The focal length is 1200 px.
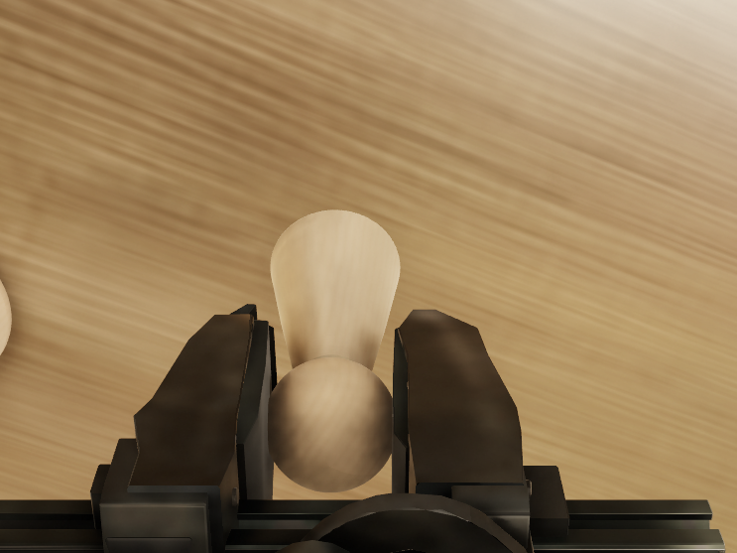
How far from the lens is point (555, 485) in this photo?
15.8 cm

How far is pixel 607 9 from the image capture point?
0.25 metres

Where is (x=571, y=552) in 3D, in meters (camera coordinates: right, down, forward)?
(0.026, 0.035, 0.153)

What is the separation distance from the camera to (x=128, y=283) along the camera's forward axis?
27.7 cm

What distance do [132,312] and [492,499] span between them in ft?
0.50

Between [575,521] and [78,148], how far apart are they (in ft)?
0.49

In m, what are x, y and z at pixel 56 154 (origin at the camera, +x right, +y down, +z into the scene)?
(-0.068, -0.027, 0.262)

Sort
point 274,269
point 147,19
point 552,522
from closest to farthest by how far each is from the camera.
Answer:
1. point 552,522
2. point 274,269
3. point 147,19

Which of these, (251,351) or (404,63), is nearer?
(251,351)

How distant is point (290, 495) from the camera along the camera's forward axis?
1.000 feet

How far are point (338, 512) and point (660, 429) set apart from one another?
0.17 metres

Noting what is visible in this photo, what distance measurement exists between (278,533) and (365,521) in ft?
0.07

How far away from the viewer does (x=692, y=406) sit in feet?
0.96

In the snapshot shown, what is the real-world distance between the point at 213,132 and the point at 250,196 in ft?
0.06

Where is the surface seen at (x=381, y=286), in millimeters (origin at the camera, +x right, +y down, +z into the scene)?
(2, 2, 209)

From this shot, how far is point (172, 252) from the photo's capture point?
0.896 feet

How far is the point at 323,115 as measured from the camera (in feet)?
0.85

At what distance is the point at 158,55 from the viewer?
0.828 feet

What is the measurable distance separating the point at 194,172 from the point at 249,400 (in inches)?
4.32

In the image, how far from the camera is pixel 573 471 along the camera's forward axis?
302 mm

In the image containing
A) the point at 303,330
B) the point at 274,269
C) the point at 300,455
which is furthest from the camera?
the point at 274,269

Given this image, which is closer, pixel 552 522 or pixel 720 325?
pixel 552 522

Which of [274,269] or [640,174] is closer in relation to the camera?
[274,269]
